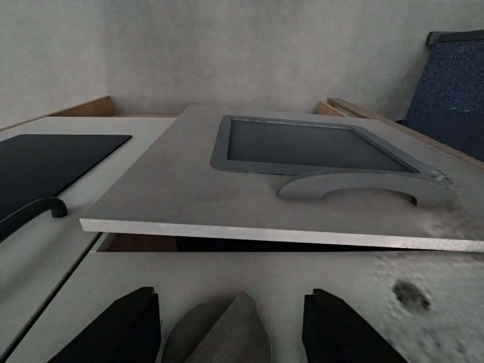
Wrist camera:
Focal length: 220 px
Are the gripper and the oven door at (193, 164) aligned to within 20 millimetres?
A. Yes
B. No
B

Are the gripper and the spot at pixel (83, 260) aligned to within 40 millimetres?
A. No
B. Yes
A

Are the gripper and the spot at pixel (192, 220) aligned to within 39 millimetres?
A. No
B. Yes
B

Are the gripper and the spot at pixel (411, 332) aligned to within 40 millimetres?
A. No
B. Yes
A

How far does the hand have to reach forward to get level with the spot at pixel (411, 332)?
11 millimetres

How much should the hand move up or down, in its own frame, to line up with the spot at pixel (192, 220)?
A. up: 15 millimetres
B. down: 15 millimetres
A

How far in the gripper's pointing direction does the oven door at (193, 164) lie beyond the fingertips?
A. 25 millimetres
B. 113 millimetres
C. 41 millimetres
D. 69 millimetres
B

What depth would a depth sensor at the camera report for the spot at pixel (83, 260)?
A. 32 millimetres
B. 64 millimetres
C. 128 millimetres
C

